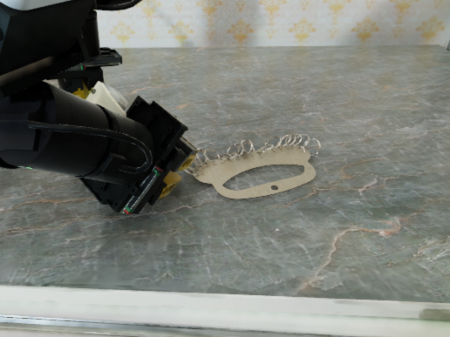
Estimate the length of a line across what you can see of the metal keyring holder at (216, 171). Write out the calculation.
Real size ≈ 14.1 cm
Edges: (193, 176), (307, 161)
Size in the image = √((307 - 193)² + (176 - 161)²) = 115 px
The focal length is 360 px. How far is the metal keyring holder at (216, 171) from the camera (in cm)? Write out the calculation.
Distance = focal length × real size / size in the image = 360 × 14.1 / 115 = 44.1 cm
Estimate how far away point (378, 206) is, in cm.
37.2
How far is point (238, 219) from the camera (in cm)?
36.2
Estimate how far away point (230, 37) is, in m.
0.867
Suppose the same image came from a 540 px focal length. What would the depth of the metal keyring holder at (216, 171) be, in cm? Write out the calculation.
Distance = focal length × real size / size in the image = 540 × 14.1 / 115 = 66.2 cm
